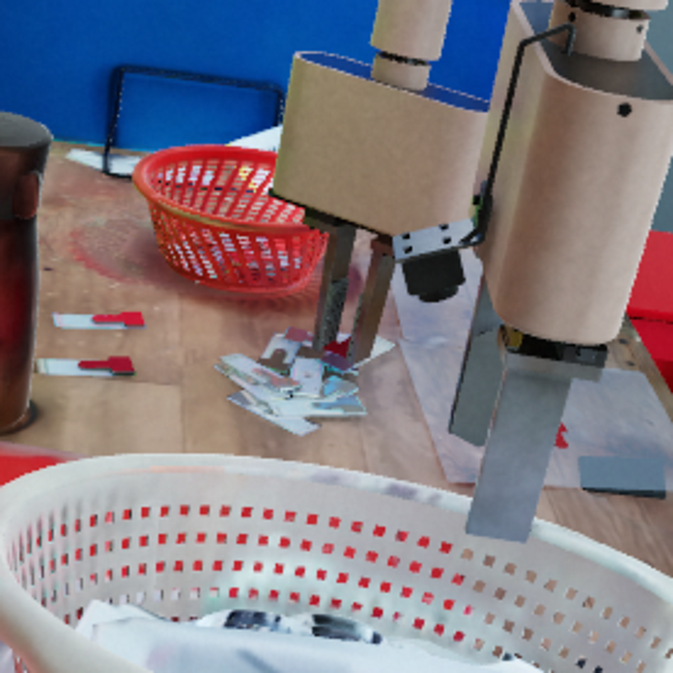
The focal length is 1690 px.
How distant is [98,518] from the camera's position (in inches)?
30.97

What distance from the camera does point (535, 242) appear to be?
614mm

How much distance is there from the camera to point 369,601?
85.3cm

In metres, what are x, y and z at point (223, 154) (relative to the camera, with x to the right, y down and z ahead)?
(-0.092, -0.148, 1.380)

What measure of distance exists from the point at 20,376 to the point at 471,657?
357 millimetres

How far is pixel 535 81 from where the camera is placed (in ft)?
2.035

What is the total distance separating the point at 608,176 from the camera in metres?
0.599

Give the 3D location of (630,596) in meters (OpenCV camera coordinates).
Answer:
(0.137, 0.121, 0.789)

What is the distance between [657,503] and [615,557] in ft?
0.970

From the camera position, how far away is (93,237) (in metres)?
1.352

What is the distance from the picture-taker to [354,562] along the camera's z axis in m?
0.856

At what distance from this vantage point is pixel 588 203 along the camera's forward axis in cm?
60.3
